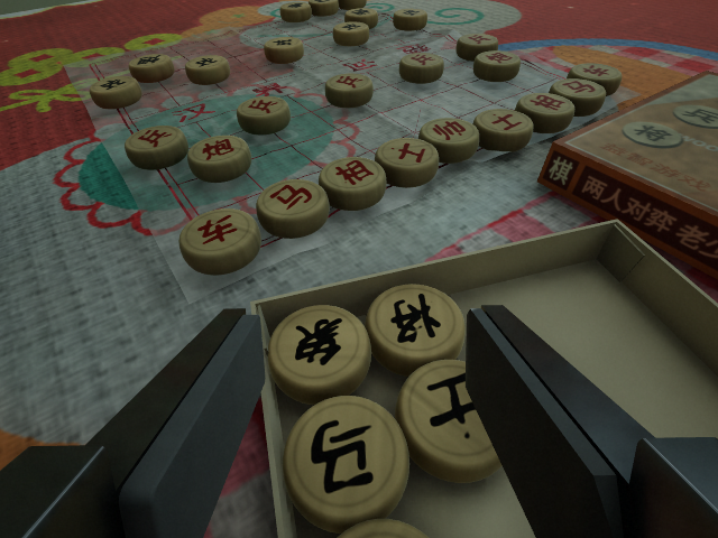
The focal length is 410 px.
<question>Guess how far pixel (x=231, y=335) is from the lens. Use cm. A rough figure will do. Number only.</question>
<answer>7</answer>
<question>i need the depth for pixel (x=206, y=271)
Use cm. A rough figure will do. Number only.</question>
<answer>14</answer>
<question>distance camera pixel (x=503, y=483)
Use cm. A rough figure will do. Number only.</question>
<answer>10</answer>
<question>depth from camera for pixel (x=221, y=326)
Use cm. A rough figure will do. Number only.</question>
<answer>7</answer>
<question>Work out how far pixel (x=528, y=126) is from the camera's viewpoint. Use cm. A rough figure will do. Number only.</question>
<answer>19</answer>
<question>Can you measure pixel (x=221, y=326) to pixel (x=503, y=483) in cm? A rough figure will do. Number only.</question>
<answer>7</answer>
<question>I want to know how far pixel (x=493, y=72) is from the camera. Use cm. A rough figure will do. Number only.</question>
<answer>25</answer>
